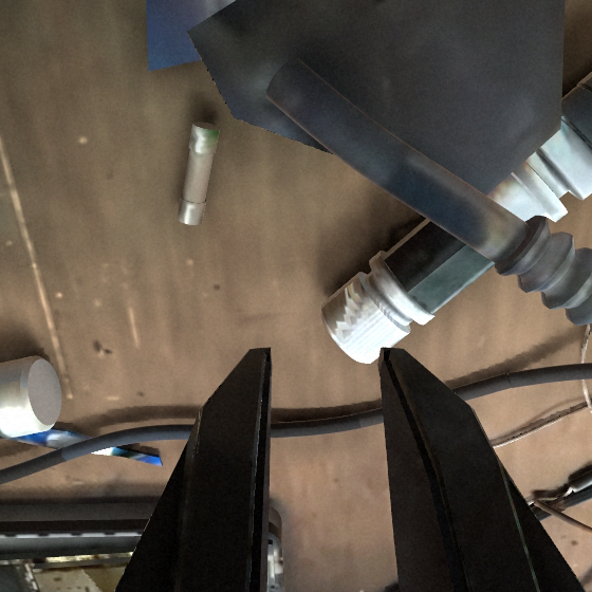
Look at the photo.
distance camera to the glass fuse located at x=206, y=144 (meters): 0.113
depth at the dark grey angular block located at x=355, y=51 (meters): 0.068
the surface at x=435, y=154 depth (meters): 0.073
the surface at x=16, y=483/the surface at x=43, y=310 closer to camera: surface at x=43, y=310
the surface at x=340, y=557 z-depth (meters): 0.173
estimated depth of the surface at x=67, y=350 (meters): 0.139
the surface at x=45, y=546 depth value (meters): 0.159
